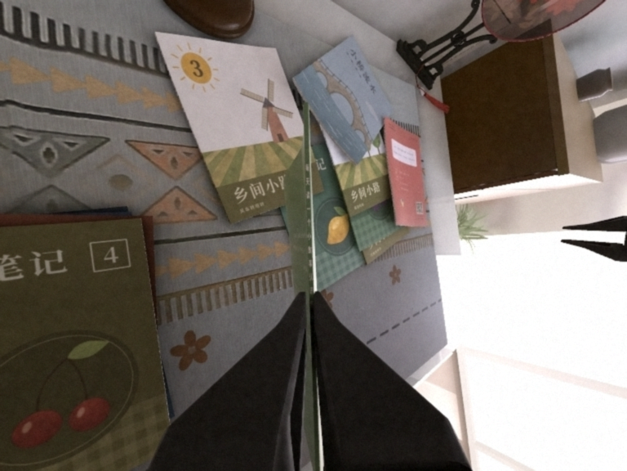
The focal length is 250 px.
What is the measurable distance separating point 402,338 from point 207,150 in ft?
1.671

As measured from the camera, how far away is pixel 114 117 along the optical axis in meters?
0.256

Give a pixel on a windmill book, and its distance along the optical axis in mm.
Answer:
(255,141), 345 mm

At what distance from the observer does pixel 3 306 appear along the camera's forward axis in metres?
0.187

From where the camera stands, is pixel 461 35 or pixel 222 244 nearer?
pixel 222 244

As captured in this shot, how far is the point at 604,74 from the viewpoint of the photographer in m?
0.796

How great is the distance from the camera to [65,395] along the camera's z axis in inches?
7.99

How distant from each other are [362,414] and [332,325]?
0.112ft

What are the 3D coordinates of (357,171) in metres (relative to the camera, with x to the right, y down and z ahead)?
(0.080, -0.117, 0.454)

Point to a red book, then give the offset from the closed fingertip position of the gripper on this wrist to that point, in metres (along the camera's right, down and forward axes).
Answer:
(30,220), offset (-0.228, -0.043, 0.086)

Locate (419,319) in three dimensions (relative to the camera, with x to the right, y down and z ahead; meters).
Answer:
(0.245, 0.194, 0.576)

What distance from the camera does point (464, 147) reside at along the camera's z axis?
2.513 ft

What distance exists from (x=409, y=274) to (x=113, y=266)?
527 mm

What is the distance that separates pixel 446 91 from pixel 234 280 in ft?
2.842

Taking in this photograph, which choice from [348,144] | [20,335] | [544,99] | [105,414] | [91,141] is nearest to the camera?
[20,335]

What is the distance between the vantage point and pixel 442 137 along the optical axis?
2.377 feet

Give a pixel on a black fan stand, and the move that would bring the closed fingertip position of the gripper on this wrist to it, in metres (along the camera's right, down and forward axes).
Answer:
[410,58], offset (0.241, -0.468, 0.500)

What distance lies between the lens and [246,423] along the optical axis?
42 millimetres

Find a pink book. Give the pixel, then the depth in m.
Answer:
(409,201), 0.569 m

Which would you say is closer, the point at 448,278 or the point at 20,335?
the point at 20,335

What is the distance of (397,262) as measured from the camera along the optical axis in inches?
21.22
